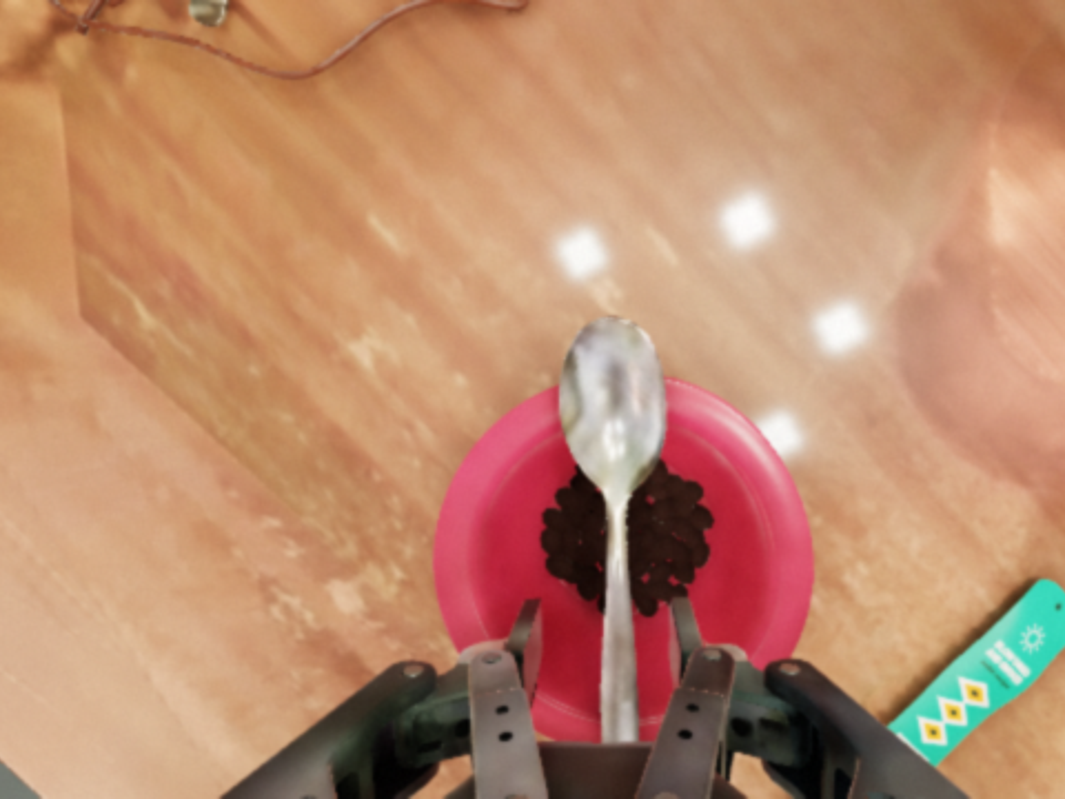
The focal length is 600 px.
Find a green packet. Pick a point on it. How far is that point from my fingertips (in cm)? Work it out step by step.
Where the fingertips would meet: pixel (606, 625), depth ≈ 20.3 cm
Green packet: pixel (964, 700), depth ≈ 28.1 cm
Forward = object depth − fingertip depth = 28.1 − 20.3 = 7.8 cm
Right of the fingertips ≈ 16.4 cm
Down from the fingertips ≈ 6.4 cm
Total distance = √(forward² + right² + down²) = √(7.8² + 16.4² + 6.4²) = 19.3 cm
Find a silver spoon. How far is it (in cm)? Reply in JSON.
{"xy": [629, 378], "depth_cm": 22.6}
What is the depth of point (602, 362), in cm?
22.2
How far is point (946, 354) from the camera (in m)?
0.279
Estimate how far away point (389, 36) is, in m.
0.268
